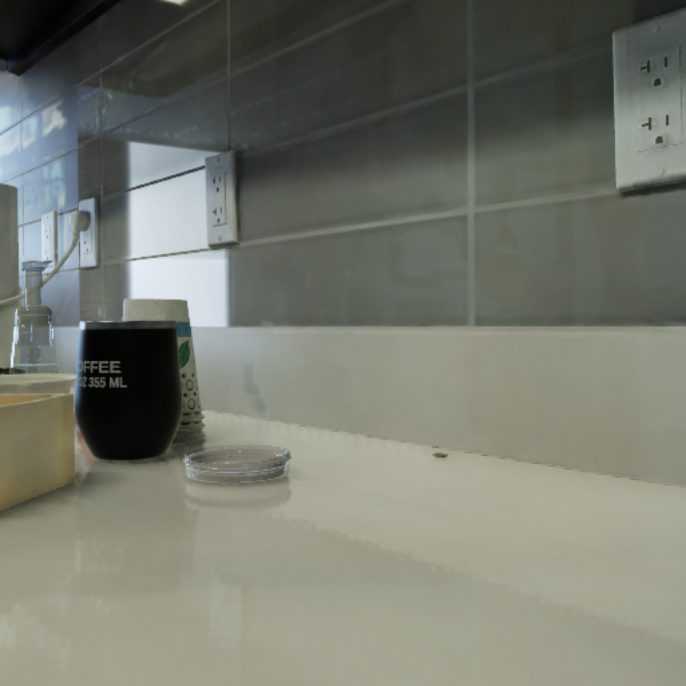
In this image, the depth of the black tumbler at pixel x=145, y=361 is roughly 0.671 m.
In this image, the depth of the clear tumbler lid at pixel x=276, y=459 is roughly 0.594 m.
From where the picture was taken, the point at x=482, y=404 is about 0.709 m away.
In camera coordinates, the point at x=516, y=536 has a depth of 0.443 m.
The point at x=396, y=257 is at a depth of 0.800 m.
In this image, the depth of the point at x=334, y=484 is roughly 0.584 m.
In the comparison between the point at x=297, y=256 and the point at x=76, y=625, the closer to the camera is the point at x=76, y=625.
